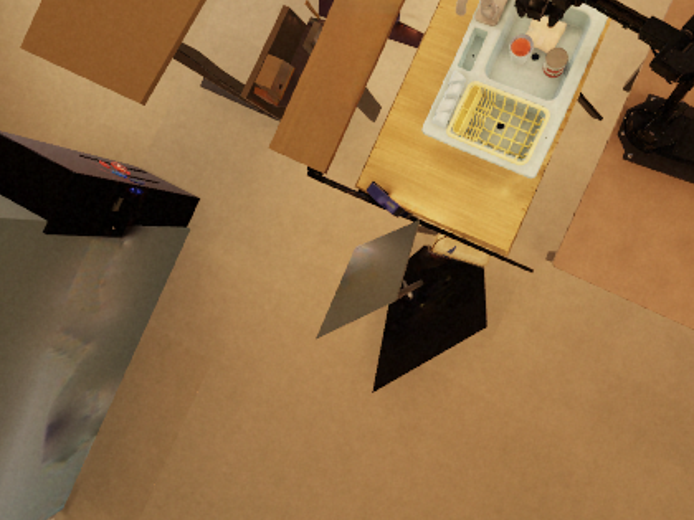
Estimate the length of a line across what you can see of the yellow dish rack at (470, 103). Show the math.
Actual size ≈ 18.5 cm
Edges: (457, 105), (538, 139)
Size in the image = √((538 - 457)² + (139 - 105)²) = 88 px
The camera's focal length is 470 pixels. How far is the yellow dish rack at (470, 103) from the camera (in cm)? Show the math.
Depth = focal length · actual size / size in the image = 470 · 18.5 / 88 = 98.8 cm
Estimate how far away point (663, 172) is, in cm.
102.2
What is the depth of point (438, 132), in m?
1.02
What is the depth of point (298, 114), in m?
1.09
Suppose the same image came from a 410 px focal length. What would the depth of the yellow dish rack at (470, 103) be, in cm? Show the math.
Depth = focal length · actual size / size in the image = 410 · 18.5 / 88 = 86.2 cm
